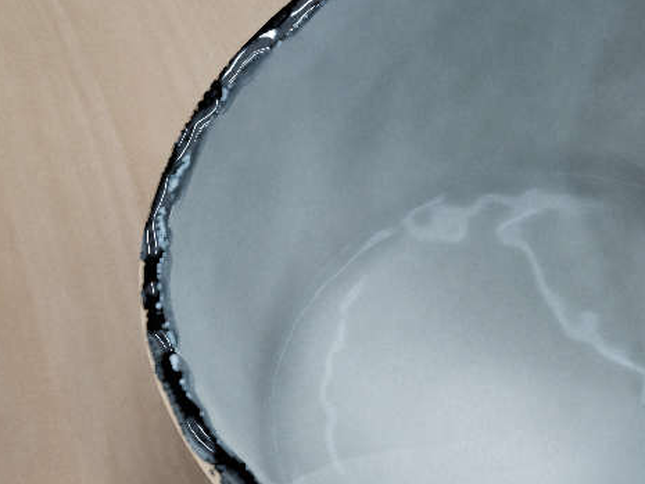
estimated 3D distance, pixel column 13, row 114 to the white bowl near column 454, row 327 (centimeters):
14.2
nearer the camera, pixel column 332, row 10 or pixel column 144, row 157:
pixel column 332, row 10
real distance pixel column 375, row 147 to pixel column 555, row 411 (centimeters):
6.3
pixel column 455, row 257 to pixel column 144, row 157 straight line (centimeters):
9.5
